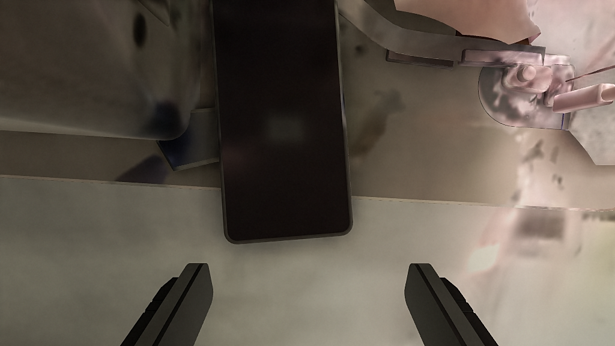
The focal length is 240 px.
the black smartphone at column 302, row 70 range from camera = 13.9 cm
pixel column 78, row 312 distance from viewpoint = 16.4 cm
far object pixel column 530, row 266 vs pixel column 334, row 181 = pixel column 530, row 266
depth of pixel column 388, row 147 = 15.7 cm
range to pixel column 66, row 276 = 16.2 cm
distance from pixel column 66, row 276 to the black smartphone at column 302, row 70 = 21.0 cm
